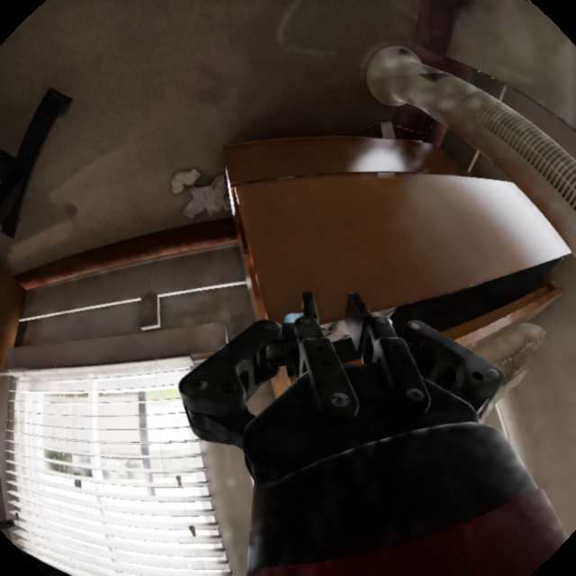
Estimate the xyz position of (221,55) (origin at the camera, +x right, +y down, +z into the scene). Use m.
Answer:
(-0.183, -0.645, 0.496)

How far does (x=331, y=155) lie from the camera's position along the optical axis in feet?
2.173

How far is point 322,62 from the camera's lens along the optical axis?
0.573 metres

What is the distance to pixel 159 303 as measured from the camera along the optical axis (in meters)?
0.971

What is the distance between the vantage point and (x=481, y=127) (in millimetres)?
380

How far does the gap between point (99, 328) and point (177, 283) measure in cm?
40.2

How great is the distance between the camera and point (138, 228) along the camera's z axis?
916mm

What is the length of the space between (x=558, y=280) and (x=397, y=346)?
3.055ft

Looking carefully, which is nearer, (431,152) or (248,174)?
(248,174)

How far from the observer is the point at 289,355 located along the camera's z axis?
0.123m

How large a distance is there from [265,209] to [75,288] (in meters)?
1.212

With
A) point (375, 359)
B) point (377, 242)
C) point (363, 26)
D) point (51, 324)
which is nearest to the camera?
point (375, 359)

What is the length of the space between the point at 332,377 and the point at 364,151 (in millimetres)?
787

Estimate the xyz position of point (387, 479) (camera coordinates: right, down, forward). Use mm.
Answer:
(16, 31, 32)

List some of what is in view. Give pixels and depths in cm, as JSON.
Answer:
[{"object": "blind slat", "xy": [198, 526], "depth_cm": 46.4}, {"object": "larger crumpled tissue", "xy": [200, 195], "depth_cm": 86.3}]

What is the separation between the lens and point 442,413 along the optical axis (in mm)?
70

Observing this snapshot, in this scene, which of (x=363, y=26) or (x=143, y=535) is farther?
(x=363, y=26)

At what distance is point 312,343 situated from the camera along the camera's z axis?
0.328 ft
